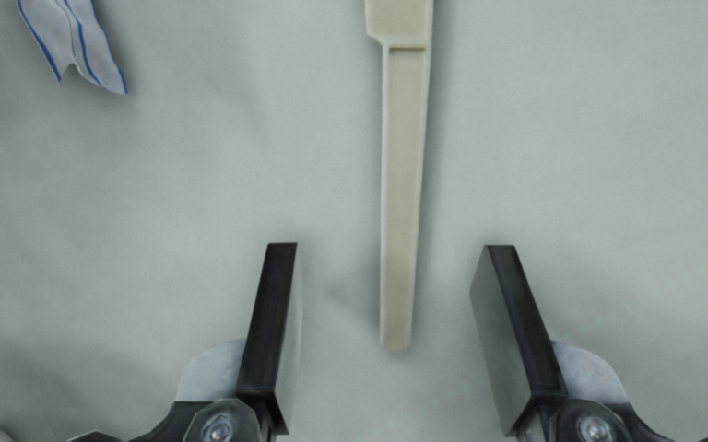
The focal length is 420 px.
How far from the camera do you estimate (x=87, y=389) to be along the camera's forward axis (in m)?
0.129

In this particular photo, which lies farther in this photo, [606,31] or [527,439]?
[606,31]

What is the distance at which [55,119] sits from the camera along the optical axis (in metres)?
0.109

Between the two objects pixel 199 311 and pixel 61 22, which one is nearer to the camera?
pixel 61 22

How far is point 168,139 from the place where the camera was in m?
0.111

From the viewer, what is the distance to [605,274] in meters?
0.123

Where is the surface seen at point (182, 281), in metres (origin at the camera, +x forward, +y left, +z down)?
(0.121, 0.050, 0.018)

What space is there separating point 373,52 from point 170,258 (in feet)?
0.262

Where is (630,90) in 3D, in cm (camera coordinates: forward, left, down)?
(11.0, -7.3, -3.4)

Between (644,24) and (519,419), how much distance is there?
101 millimetres

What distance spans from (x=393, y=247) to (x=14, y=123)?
105 millimetres

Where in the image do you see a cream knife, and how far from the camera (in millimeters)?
[398,109], 105 millimeters

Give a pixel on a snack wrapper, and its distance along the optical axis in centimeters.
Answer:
(50,21), 8.5 centimeters

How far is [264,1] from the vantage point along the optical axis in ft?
0.338

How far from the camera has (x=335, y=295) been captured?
0.404 feet

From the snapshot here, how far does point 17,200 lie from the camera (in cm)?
11.4

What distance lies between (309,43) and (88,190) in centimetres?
7.2

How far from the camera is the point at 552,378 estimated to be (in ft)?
0.248
